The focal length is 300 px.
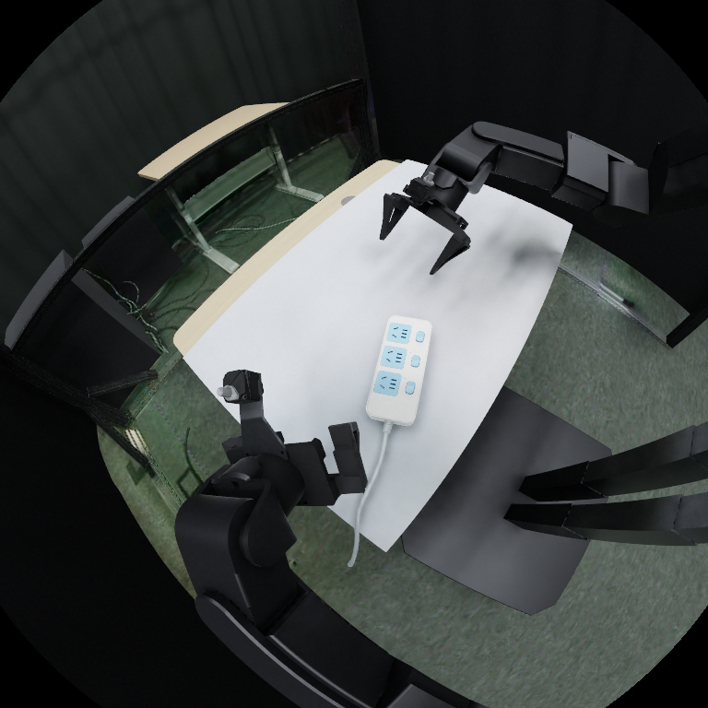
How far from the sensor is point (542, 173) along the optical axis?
0.341m

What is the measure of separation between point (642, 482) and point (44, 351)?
1.942 metres

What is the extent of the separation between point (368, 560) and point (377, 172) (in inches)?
50.40

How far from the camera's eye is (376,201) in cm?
65.9

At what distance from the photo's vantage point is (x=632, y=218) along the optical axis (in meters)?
0.295

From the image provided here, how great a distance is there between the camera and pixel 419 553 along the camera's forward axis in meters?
0.704

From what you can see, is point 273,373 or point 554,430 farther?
point 554,430

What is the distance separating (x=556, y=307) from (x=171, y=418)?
199.5 cm

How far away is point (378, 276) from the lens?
54.7 centimetres

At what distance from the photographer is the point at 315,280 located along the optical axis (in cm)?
56.3

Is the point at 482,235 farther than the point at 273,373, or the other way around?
the point at 482,235

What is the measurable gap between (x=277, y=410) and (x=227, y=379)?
0.229m

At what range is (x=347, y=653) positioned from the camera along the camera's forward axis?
5.60 inches

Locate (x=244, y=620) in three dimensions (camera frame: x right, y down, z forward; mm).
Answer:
(-72, 175, 132)

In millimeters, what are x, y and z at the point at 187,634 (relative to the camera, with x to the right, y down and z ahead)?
(-491, 828, 501)

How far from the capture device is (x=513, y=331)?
45.7 cm

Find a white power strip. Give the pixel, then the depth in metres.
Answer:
(404, 332), 0.452 metres

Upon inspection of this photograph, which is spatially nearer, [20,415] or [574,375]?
[20,415]
